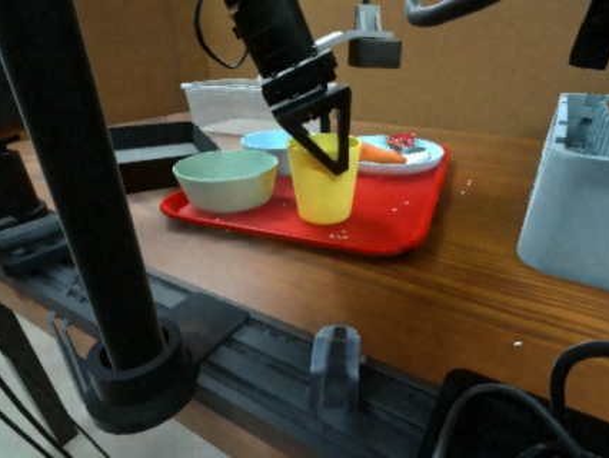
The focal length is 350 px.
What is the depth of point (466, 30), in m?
0.75
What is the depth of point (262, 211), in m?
0.41
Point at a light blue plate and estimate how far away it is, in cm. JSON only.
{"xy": [438, 152], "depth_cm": 58.8}
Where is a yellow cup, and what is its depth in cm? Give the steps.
Position in the image: (310, 191)
Opposite edges: (293, 181), (355, 179)
Size in the image = sqrt((355 - 293)^2 + (181 - 179)^2) = 62 px
Actual size ≈ 6.4 cm
Depth = focal length * actual size / size in the image = 350 * 6.4 / 62 = 36.1 cm
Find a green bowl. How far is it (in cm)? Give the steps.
Position in the image: (226, 188)
Opposite edges: (179, 182), (274, 182)
Size in the image = 274 - 179 = 95 px
Actual size ≈ 10.3 cm
Depth = focal length * actual size / size in the image = 350 * 10.3 / 95 = 37.9 cm
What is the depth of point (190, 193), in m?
0.39
